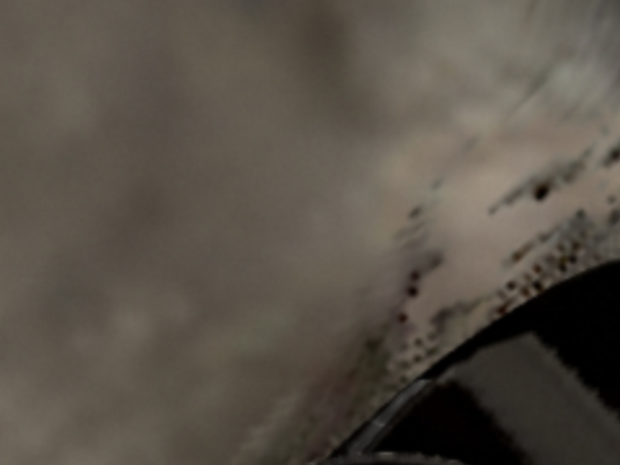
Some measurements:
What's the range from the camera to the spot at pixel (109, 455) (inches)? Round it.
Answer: 8
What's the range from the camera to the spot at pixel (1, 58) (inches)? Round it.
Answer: 7
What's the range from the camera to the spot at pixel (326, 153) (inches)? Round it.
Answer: 8
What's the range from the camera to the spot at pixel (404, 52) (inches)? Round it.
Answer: 8
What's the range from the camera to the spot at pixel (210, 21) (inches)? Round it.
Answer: 7
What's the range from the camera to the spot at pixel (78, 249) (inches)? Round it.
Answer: 8
